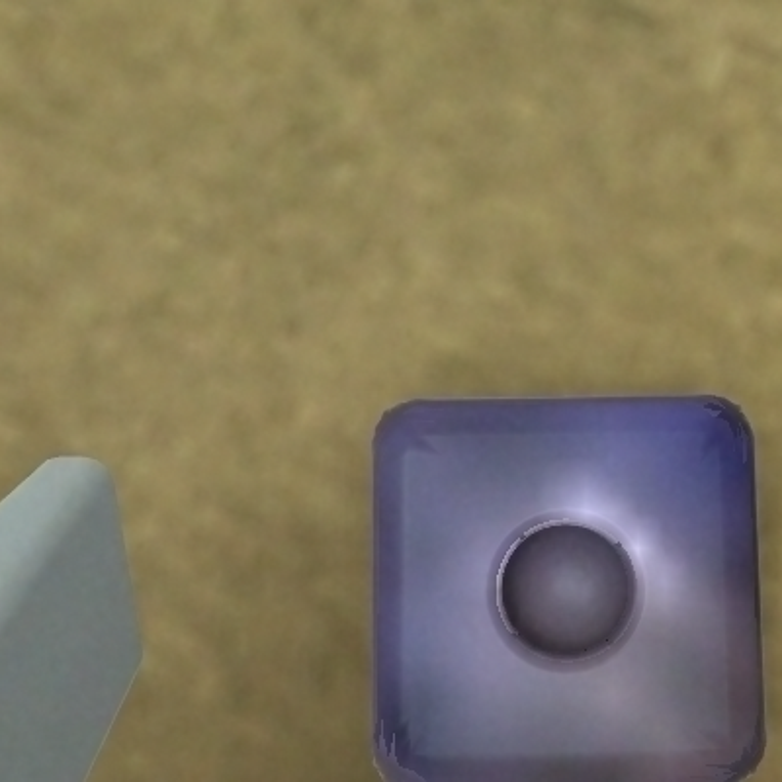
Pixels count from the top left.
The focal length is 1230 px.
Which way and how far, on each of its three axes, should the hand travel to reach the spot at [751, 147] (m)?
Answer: 0.021 metres to the right, then 0.016 metres up, then 0.065 metres forward
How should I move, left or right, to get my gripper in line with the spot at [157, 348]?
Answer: left
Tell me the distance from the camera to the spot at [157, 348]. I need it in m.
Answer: 0.143 metres
